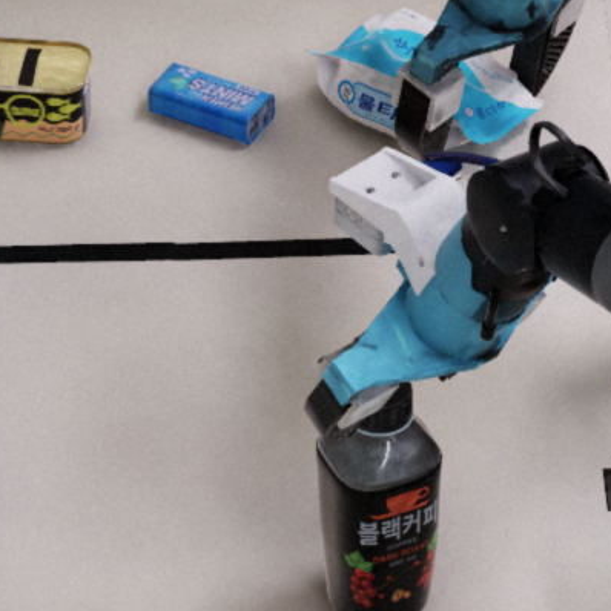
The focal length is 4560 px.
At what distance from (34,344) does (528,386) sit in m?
0.32

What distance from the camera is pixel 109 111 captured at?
10.232ft

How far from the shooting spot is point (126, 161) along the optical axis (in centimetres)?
307.5

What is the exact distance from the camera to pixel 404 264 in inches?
98.96

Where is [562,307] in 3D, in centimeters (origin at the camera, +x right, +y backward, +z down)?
(16.7, -295.1, 0.1)

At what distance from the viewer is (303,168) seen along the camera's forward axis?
120.77 inches

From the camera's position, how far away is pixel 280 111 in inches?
122.70

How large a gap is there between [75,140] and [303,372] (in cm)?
28.5

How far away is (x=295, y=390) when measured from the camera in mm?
2891

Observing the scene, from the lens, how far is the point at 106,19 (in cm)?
320.1

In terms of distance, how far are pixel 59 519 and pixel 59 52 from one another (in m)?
0.42

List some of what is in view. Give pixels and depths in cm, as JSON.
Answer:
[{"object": "coffee bottle", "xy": [363, 568], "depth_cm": 268.0}]

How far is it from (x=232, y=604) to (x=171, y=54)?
0.56 metres

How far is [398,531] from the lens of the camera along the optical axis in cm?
266.8

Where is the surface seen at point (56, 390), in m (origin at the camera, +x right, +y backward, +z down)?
(-0.158, -2.893, 0.054)
